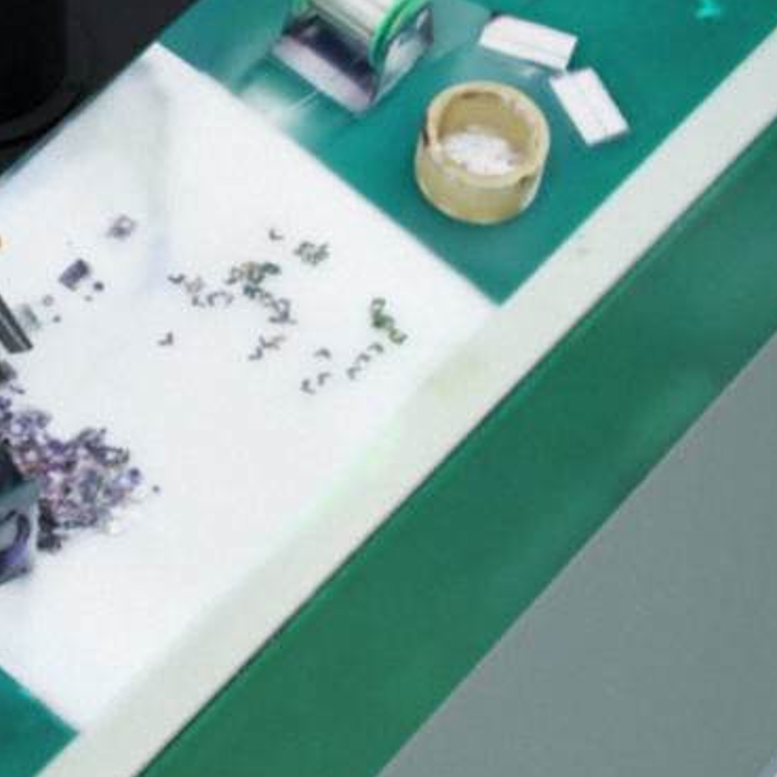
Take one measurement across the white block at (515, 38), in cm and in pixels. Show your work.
Real size ≈ 6.7 cm
Edges: (484, 29), (570, 56)
Apparent size = sqrt((570 - 484)^2 + (56 - 29)^2) = 90 px
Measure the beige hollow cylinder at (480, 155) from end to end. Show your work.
Real size ≈ 10.0 cm
Edges: (464, 221), (498, 84)
Apparent size = sqrt((498 - 464)^2 + (221 - 84)^2) = 141 px
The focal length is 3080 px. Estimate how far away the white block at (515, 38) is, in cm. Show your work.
Distance = focal length * real size / apparent size = 3080 * 6.7 / 90 = 229.3 cm
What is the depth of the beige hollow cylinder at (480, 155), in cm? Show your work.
Distance = focal length * real size / apparent size = 3080 * 10.0 / 141 = 218.4 cm
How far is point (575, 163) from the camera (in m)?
2.225
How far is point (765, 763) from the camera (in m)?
0.844
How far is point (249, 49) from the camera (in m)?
2.254
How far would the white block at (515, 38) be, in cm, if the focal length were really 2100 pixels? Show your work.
Distance = focal length * real size / apparent size = 2100 * 6.7 / 90 = 156.3 cm
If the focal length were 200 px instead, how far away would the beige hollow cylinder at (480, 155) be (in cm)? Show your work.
Distance = focal length * real size / apparent size = 200 * 10.0 / 141 = 14.2 cm
